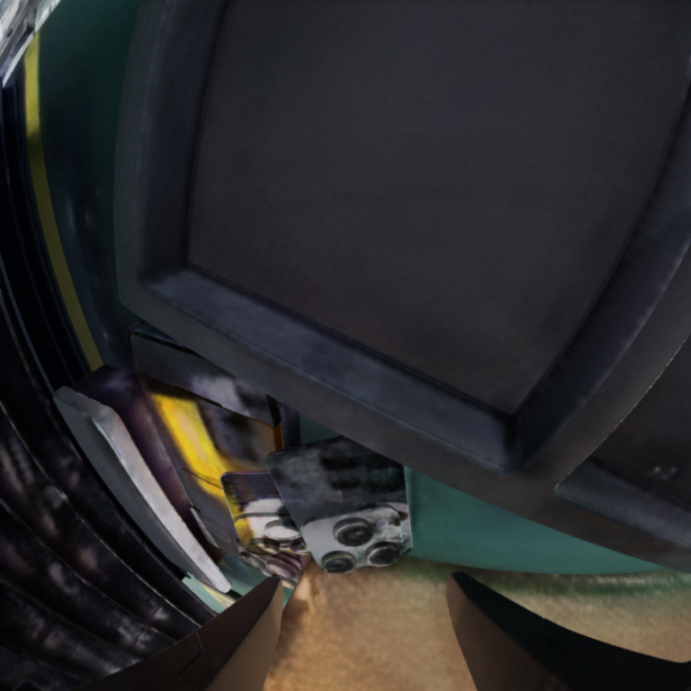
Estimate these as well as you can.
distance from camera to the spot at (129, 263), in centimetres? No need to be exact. 7 cm.
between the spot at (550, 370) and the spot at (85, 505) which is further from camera The spot at (85, 505).
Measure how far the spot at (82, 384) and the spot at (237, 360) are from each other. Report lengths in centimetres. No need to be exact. 12 cm.
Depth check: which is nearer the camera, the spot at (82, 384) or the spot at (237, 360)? The spot at (237, 360).
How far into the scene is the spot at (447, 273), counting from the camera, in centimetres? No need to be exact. 6 cm.
